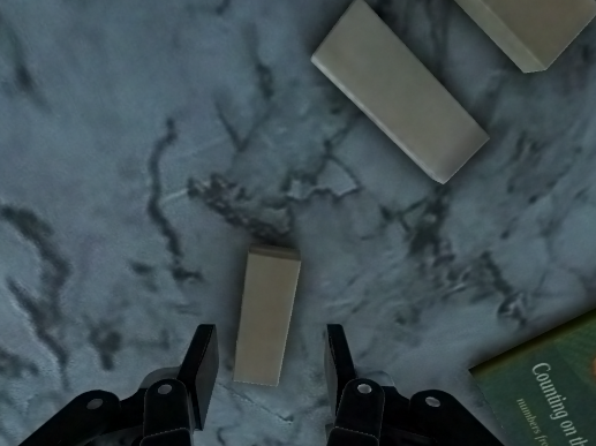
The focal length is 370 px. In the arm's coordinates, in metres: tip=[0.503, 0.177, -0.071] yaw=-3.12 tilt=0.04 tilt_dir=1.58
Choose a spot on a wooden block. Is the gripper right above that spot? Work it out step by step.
Wooden block: pixel (265, 305)
Spot straight below the gripper: (273, 310)
Error right in the picture ≈ -0.004 m
Error up in the picture ≈ 0.003 m
Picture right, in the arm's axes = (cos(yaw), sin(yaw)) = (cos(-3.12), sin(-3.12)) = (-1.000, -0.022)
Picture up, in the arm's axes = (-sin(yaw), cos(yaw)) = (0.022, -1.000)
Move = error right * picture right + error up * picture up = -0.004 * (-1.000, -0.022) + 0.003 * (0.022, -1.000) = (0.004, -0.003) m
New position = tip + move = (0.503, 0.177) + (0.004, -0.003) = (0.507, 0.174) m
Length of the move = sqrt(0.004^2 + (-0.003)^2) = 0.005 m
Lined up (within 0.02 m)? 0.005 < 0.02, so yes
